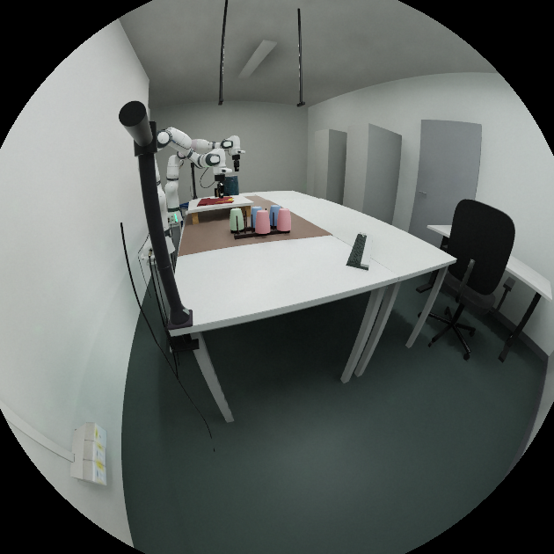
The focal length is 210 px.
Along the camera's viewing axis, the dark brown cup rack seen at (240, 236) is 40.6 inches out.
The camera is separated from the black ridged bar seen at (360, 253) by 34.0 inches.
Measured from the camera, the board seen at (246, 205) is 54.1 inches away.
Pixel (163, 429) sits 31.3 inches from the camera.
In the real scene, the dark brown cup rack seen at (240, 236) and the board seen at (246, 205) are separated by 17.7 inches, point to point.
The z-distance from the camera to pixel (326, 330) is 59.7 inches.
